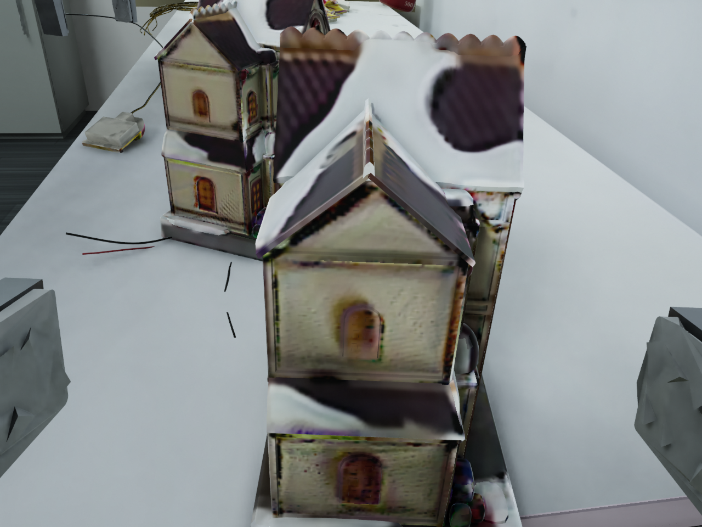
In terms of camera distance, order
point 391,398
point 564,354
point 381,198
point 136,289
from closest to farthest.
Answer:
point 381,198 < point 391,398 < point 564,354 < point 136,289

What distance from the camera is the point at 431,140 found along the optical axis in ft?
0.473

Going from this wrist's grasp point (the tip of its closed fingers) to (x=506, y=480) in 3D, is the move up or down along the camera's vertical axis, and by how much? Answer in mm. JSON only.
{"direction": "down", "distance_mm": 54}

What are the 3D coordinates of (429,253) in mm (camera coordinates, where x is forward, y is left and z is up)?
(123, -17, 2)

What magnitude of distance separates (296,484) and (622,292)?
0.206 m

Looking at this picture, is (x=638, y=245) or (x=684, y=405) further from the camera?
(x=638, y=245)

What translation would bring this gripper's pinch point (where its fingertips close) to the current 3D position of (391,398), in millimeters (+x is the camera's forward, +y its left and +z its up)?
(72, -10, -21)

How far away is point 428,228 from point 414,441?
5.7 cm

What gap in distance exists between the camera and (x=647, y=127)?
515mm

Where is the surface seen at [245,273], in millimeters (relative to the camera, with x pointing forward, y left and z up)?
(292, 53, -5)

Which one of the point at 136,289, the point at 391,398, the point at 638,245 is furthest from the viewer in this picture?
the point at 638,245

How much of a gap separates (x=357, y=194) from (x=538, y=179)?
0.326 meters

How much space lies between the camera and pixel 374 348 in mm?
136

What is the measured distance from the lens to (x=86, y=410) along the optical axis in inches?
8.23

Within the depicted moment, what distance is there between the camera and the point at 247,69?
0.885 ft

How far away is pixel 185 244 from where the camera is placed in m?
0.314

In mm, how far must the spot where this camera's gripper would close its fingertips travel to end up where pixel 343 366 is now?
71

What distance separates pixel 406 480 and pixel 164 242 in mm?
210

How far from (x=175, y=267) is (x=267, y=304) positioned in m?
0.178

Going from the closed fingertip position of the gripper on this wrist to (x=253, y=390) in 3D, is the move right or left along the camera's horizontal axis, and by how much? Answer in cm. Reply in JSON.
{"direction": "left", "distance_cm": 3.7}

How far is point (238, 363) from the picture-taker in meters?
0.233

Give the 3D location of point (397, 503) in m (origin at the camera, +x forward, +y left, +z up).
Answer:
(0.157, -0.013, -0.064)

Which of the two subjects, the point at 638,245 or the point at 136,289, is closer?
the point at 136,289

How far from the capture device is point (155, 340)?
24.4cm

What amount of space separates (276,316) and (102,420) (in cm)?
11.0

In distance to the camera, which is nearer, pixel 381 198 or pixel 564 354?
pixel 381 198

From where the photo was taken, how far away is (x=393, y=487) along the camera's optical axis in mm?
154
